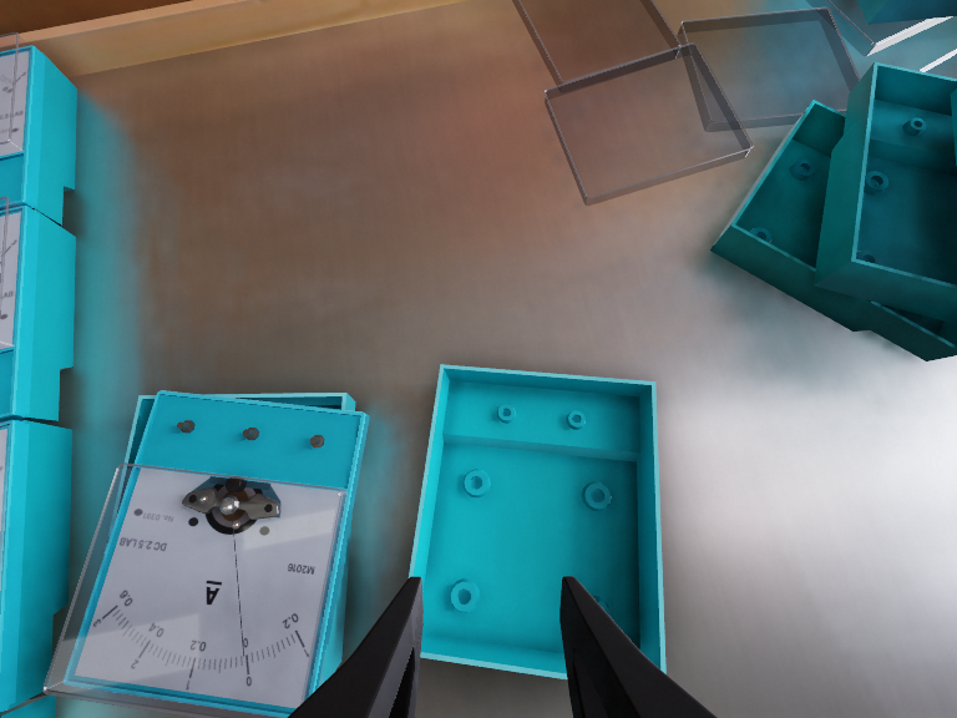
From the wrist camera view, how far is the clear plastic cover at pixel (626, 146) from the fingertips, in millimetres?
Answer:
238
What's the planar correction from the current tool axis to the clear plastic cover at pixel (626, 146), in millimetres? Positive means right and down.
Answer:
80, -131
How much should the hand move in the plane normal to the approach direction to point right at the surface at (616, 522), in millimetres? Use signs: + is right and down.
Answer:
57, 35
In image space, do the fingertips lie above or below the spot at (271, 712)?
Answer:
above
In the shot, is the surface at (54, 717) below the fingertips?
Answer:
yes
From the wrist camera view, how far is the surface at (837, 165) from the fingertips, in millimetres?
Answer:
255
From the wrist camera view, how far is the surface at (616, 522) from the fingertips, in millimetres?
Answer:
98
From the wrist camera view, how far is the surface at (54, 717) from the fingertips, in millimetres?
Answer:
216
